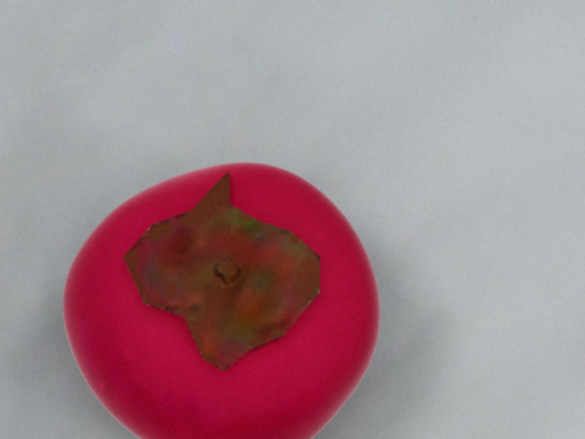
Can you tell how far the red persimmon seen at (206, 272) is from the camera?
About 35.2 cm.
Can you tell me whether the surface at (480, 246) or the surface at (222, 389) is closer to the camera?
The surface at (222, 389).
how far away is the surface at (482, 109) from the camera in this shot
About 44.6 cm.
